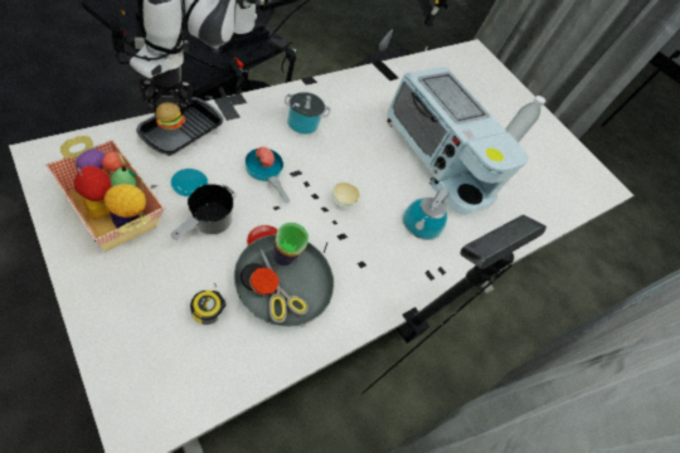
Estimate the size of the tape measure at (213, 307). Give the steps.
Actual size ≈ 8.2 cm
Opposite edges: (190, 307), (226, 307)
Size in the image = 226 - 190 = 36 px
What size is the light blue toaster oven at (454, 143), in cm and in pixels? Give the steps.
Actual size ≈ 44.6 cm
Opposite edges: (399, 84), (499, 191)
Size in the image = sqrt((499 - 399)^2 + (191 - 84)^2) = 146 px
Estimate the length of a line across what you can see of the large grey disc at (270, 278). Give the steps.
Actual size ≈ 24.9 cm
Opposite edges: (234, 269), (332, 294)
Size in the image = sqrt((332 - 234)^2 + (294 - 269)^2) = 101 px
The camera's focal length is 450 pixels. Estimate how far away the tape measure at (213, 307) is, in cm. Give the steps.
Distance from the camera = focal length * actual size / size in the image = 450 * 8.2 / 36 = 102.5 cm
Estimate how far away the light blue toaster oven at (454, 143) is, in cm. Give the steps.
Distance from the camera = focal length * actual size / size in the image = 450 * 44.6 / 146 = 137.5 cm
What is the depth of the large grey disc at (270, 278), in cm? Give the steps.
Distance from the camera = focal length * actual size / size in the image = 450 * 24.9 / 101 = 110.9 cm
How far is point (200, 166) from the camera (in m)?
1.292
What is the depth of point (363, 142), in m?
1.464
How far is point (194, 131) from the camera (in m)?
1.365
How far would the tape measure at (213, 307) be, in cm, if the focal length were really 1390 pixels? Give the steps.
Distance from the camera = focal length * actual size / size in the image = 1390 * 8.2 / 36 = 316.6 cm
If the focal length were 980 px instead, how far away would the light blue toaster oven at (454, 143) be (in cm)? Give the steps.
Distance from the camera = focal length * actual size / size in the image = 980 * 44.6 / 146 = 299.4 cm
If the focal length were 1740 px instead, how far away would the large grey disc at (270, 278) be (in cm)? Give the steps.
Distance from the camera = focal length * actual size / size in the image = 1740 * 24.9 / 101 = 429.0 cm
